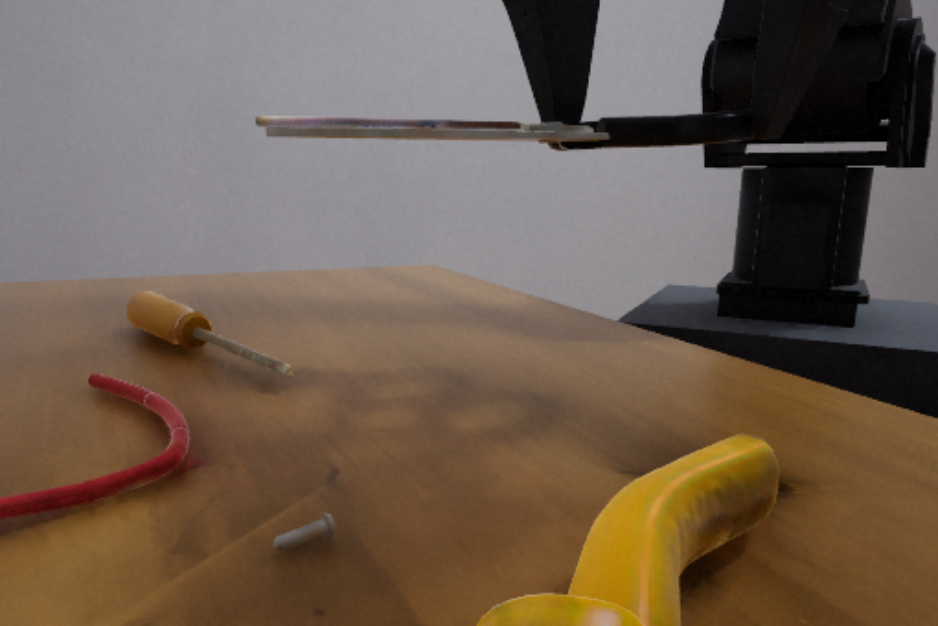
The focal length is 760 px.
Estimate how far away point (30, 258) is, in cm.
160.5
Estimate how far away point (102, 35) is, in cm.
156.1
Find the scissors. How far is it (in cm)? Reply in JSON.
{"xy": [661, 126], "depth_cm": 19.9}
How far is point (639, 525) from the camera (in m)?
0.104
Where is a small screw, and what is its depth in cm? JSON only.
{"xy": [289, 538], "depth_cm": 13.6}
